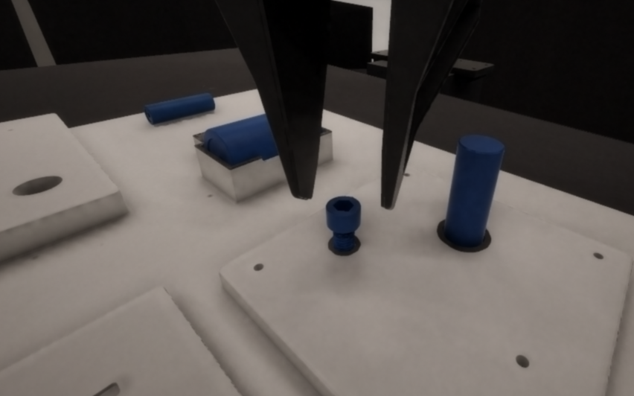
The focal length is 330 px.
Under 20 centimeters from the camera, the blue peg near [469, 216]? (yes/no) Yes.
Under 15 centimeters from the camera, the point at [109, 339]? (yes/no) Yes.
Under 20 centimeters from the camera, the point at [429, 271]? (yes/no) Yes.
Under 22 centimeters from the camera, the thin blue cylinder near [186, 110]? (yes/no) No.
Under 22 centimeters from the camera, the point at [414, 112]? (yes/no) Yes.
